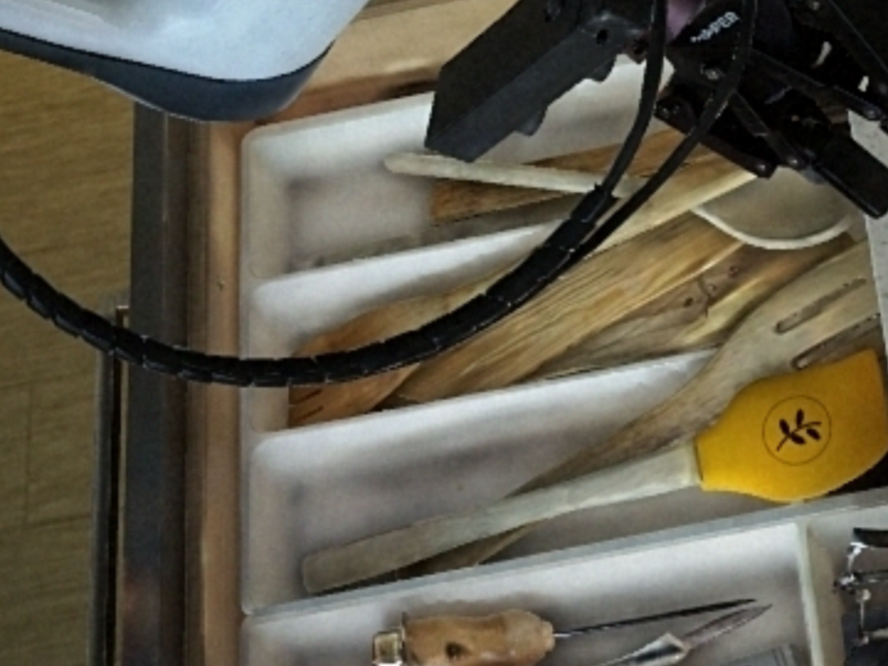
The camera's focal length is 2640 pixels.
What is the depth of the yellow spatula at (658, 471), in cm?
135.1
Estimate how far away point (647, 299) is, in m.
1.33
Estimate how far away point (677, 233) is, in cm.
134.5
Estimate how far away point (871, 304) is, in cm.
129.1
